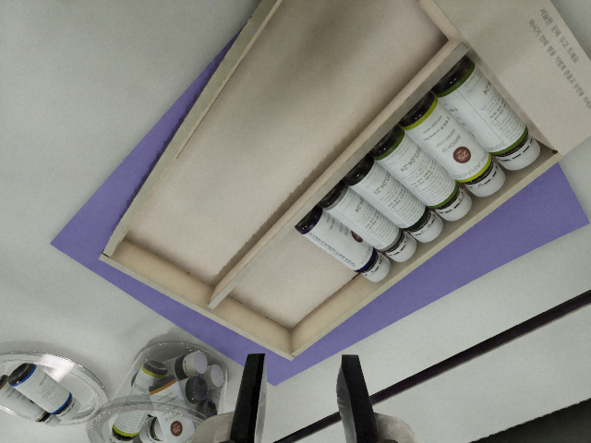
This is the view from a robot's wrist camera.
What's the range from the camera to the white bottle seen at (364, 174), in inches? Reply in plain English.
Relative to the camera, the white bottle seen at (364, 174) sits at a depth of 7.9in.
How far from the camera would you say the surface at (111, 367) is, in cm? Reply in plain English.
The surface at (111, 367) appears at a camera distance of 34.9cm.
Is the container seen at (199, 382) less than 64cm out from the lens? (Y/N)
Y
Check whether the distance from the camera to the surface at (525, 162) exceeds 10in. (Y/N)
N
